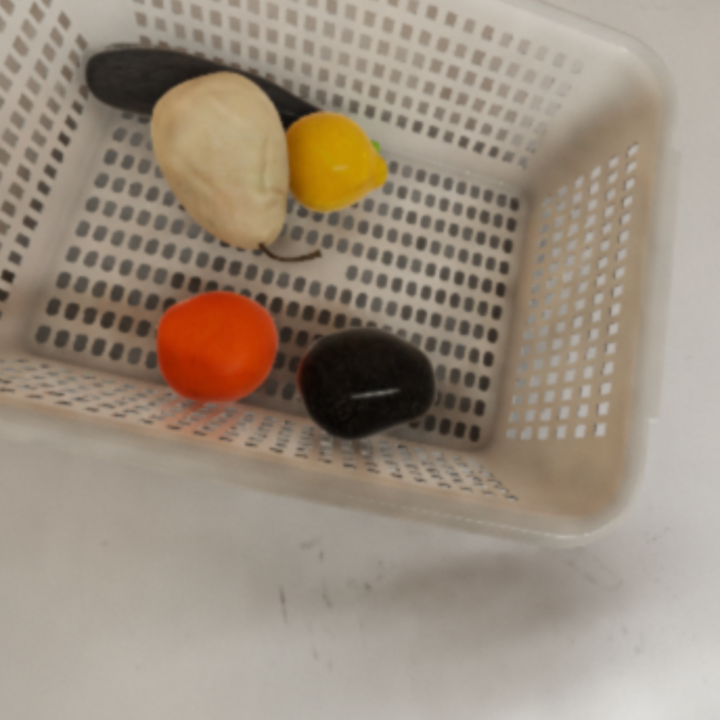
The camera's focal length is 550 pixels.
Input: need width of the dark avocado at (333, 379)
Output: 7.0 centimetres
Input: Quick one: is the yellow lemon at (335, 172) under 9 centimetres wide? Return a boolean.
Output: true
